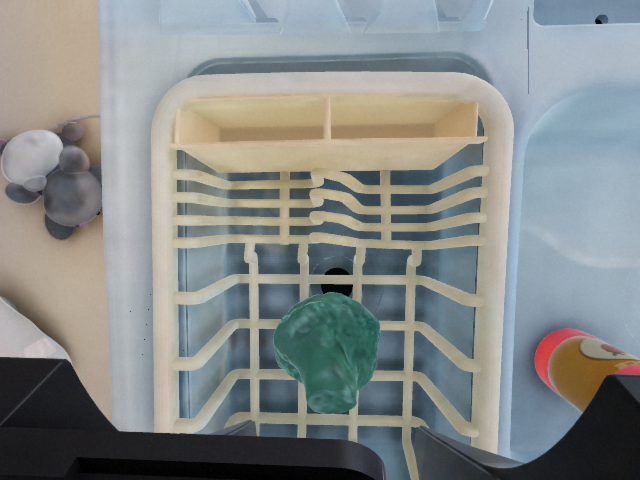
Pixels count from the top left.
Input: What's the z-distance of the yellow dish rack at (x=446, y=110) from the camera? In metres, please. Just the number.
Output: 0.169
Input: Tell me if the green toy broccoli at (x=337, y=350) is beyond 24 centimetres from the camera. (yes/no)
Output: No
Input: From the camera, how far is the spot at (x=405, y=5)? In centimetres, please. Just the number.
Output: 13.9
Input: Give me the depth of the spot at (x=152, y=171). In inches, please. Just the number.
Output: 6.0
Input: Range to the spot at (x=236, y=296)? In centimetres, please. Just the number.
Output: 21.9
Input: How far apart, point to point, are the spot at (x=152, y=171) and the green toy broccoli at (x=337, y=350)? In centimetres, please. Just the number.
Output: 9.9
